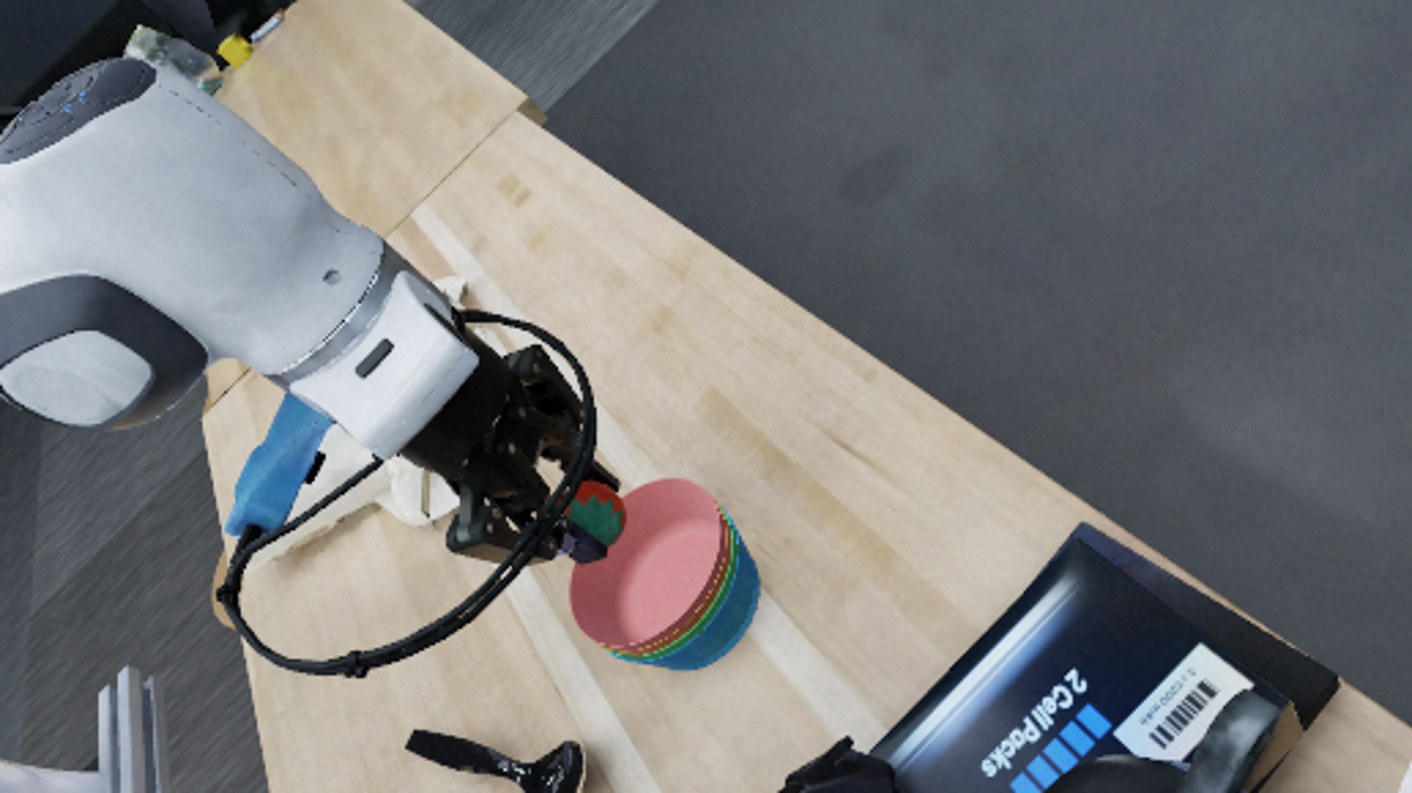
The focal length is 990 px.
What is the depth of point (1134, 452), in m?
1.699
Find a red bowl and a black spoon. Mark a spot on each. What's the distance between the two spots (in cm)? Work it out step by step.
Red bowl: pixel (669, 556), depth: about 68.9 cm
Black spoon: pixel (556, 775), depth: about 66.9 cm
Gap in the image plane: about 16.2 cm
Depth gap = 68.9 - 66.9 = 2.0 cm
Total distance = sqrt(gap in the image plane^2 + depth gap^2) = sqrt(16.2^2 + 2.0^2) = 16.3 cm
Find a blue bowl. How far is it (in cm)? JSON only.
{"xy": [690, 657], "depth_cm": 63.2}
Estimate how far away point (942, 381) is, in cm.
200.4
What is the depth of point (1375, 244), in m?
1.679
